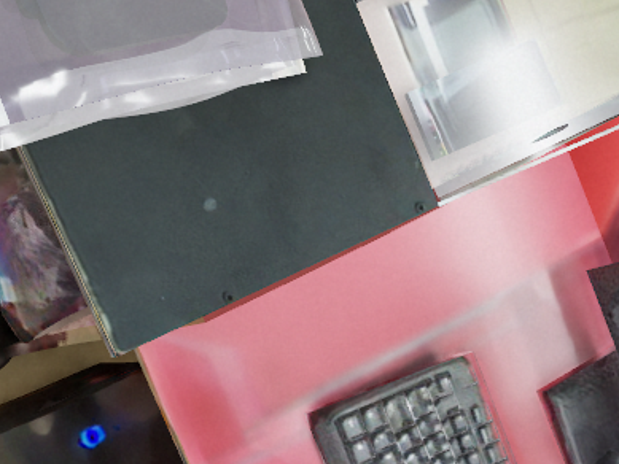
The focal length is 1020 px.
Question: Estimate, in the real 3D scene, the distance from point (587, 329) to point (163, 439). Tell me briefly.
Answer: It's about 54.4cm.

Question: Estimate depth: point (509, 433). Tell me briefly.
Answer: Maybe 92.1cm.

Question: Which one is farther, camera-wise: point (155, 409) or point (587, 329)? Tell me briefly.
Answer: Point (155, 409) is more distant.

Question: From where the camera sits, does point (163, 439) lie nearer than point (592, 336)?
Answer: No

